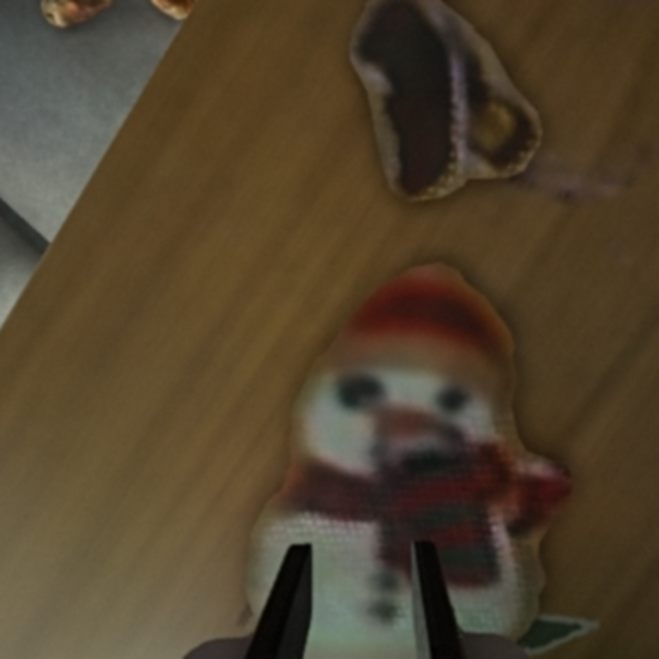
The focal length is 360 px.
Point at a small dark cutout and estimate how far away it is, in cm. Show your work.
Pixel: (426, 95)
Endpoints: (370, 109), (504, 69)
Size in pixels = √((504 − 370)² + (109 − 69)²) = 140 px
True size ≈ 4.6 cm
Distance = focal length × true size / size in pixels = 360 × 4.6 / 140 = 11.8 cm
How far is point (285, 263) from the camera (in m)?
0.125
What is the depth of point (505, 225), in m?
0.125
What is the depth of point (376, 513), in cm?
12.5
